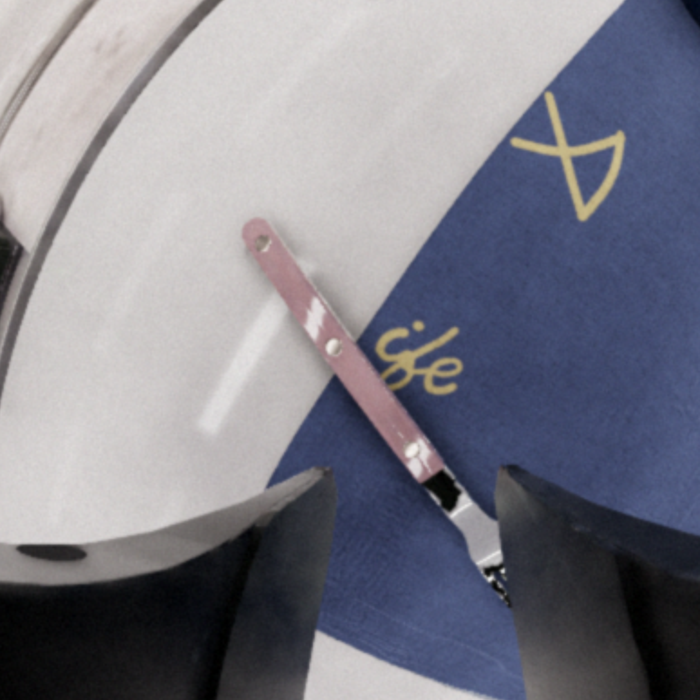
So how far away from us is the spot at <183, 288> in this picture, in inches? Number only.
6.4
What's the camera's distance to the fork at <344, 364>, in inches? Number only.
5.7
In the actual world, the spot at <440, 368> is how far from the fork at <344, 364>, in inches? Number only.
1.4
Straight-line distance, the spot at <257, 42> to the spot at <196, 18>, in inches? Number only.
2.2
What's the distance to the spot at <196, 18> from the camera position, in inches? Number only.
6.3
